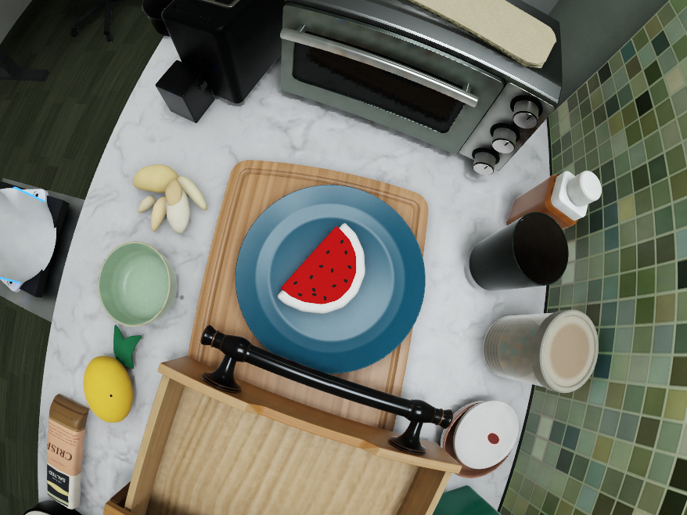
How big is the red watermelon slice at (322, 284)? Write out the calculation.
True size ~ 11.5 cm
Edges: (300, 310), (360, 243)
Size in the image = sqrt((360 - 300)**2 + (310 - 243)**2) = 90 px
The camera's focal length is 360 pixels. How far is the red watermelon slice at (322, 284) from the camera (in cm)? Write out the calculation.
Distance from the camera = focal length * true size / size in the image = 360 * 11.5 / 90 = 46.0 cm
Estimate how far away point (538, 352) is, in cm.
34.2
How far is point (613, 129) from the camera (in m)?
0.393
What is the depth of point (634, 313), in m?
0.311
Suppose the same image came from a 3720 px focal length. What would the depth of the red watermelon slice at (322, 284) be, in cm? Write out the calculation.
Distance from the camera = focal length * true size / size in the image = 3720 * 11.5 / 90 = 475.3 cm
